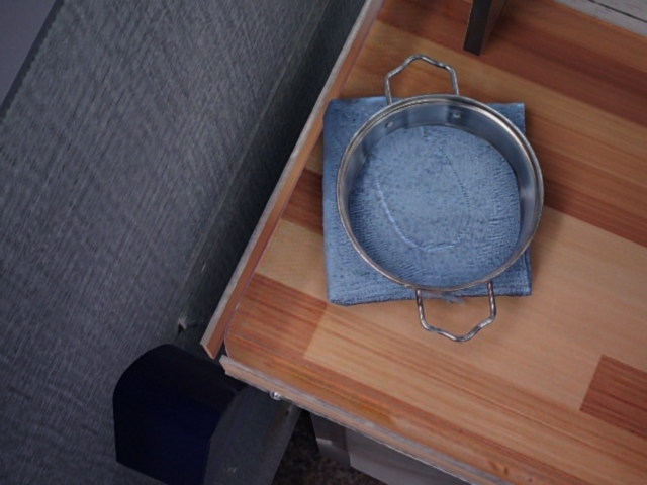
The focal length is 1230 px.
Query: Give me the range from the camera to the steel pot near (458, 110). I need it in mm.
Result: 600 millimeters
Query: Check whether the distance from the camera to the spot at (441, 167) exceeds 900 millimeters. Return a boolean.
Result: false
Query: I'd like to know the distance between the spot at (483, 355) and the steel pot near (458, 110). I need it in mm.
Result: 120 millimeters
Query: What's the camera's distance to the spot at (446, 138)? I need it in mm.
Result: 615 millimeters
